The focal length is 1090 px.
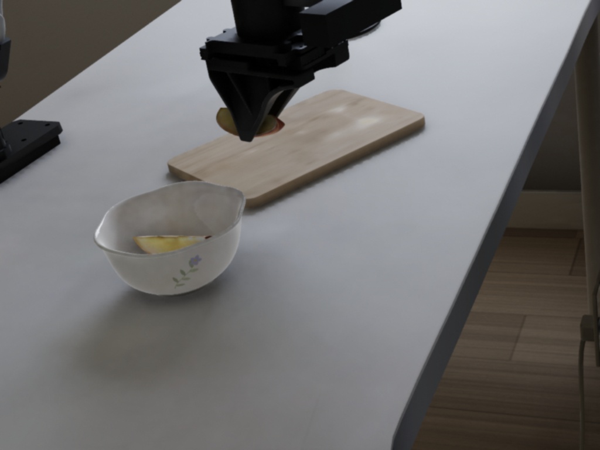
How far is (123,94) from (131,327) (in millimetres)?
546

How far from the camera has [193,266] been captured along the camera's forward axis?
32.41 inches

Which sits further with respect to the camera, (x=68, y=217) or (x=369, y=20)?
(x=68, y=217)

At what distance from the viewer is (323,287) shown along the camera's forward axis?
2.739 ft

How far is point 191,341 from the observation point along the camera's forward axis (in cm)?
79.9

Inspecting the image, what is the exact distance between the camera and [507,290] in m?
2.15

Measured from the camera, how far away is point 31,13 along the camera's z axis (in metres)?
2.57

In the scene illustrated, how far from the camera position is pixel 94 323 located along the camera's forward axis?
84.7cm

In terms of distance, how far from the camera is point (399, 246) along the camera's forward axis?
2.857ft

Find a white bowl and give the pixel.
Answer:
(204, 263)

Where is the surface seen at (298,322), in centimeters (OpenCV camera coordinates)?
(-0.1, 7.1, 79.7)

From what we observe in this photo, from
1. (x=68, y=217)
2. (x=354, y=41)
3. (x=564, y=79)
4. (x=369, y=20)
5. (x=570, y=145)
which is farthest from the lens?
(x=570, y=145)

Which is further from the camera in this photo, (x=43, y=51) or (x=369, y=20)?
(x=43, y=51)

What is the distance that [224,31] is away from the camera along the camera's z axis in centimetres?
89.4

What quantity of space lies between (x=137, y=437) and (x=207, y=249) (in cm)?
16.8

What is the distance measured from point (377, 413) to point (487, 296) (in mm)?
1495

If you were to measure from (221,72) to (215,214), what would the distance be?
0.12m

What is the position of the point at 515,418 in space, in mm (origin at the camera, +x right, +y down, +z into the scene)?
(356, 319, 1807)
